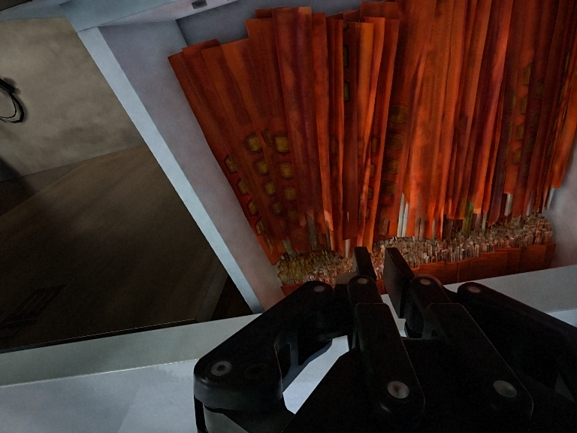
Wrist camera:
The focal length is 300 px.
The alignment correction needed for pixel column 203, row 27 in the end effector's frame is 13 cm left and 16 cm up.
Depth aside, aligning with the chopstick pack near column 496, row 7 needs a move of 9 cm right and 16 cm up.
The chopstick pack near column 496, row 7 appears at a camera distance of 21 cm.
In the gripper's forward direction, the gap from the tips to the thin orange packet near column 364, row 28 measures 9 cm.
